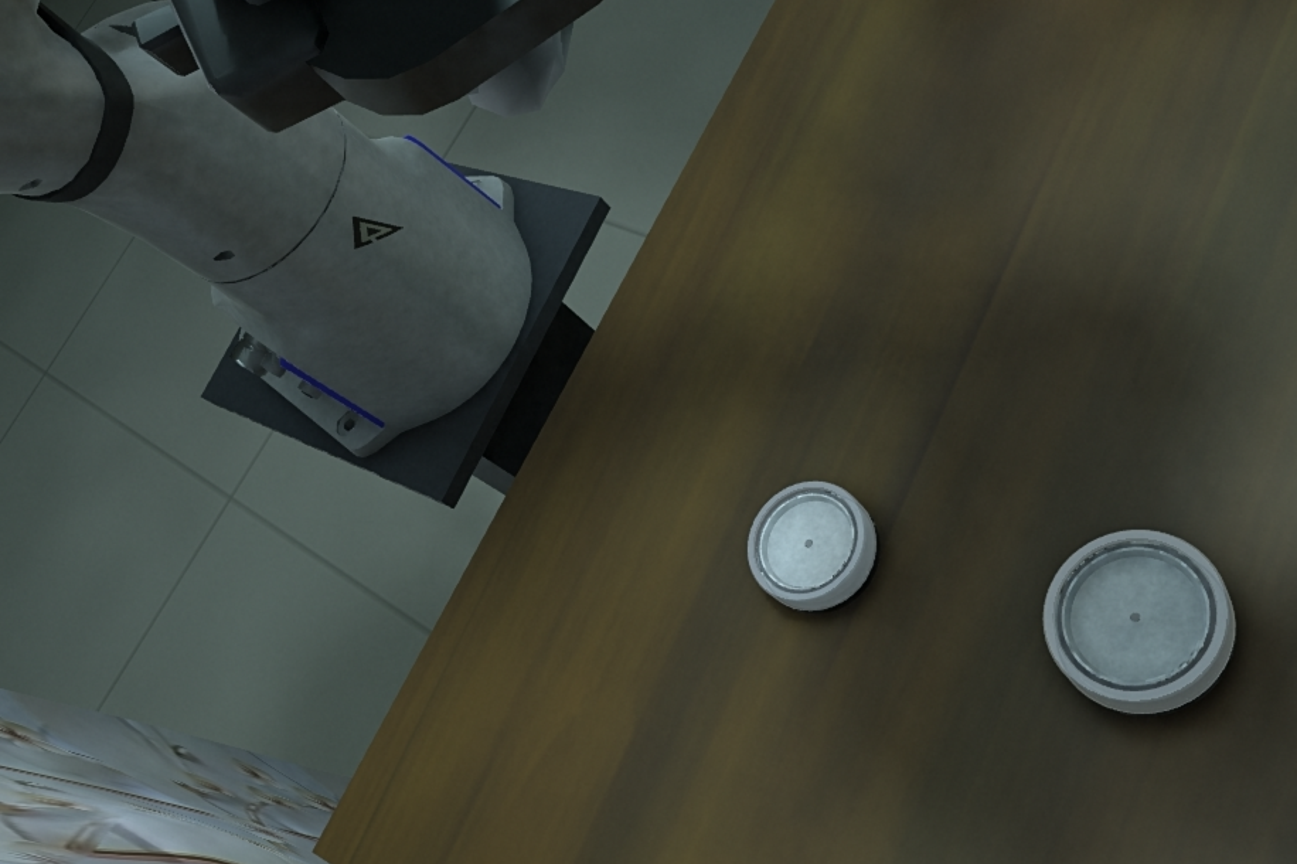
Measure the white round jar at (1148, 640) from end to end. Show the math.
Actual span ≈ 7.4 cm
Edge pixels: (1097, 538), (1183, 709)
Apparent span = √((1183 - 1097)² + (709 - 538)²) = 191 px
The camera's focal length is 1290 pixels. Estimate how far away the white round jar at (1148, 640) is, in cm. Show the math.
Distance = focal length × actual span / apparent span = 1290 × 7.4 / 191 = 50.0 cm
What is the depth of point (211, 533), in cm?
192.1
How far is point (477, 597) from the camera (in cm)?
69.3
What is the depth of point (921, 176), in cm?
66.3
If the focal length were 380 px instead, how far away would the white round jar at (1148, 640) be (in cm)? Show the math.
Distance = focal length × actual span / apparent span = 380 × 7.4 / 191 = 14.7 cm
